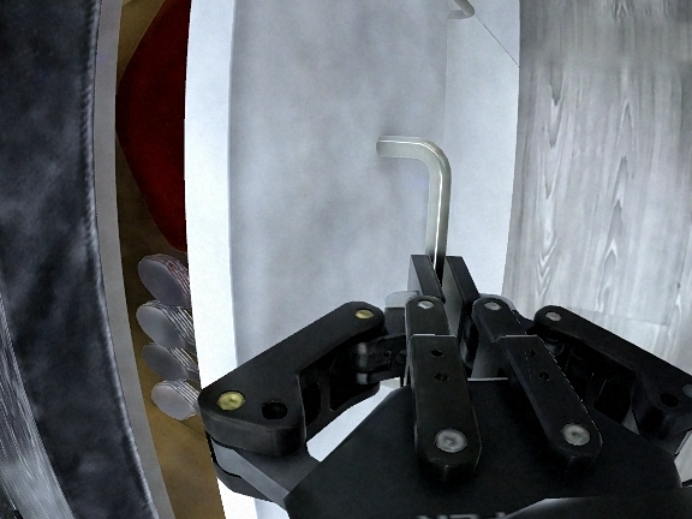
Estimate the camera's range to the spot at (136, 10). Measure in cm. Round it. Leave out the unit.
28
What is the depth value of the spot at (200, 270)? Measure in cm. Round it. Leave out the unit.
12
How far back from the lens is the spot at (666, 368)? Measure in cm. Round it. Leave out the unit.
9
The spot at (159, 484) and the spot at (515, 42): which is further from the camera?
spot at (515, 42)
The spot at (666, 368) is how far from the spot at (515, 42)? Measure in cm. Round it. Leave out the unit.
71
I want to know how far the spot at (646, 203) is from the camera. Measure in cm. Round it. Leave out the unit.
68
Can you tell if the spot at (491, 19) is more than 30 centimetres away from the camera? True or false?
true
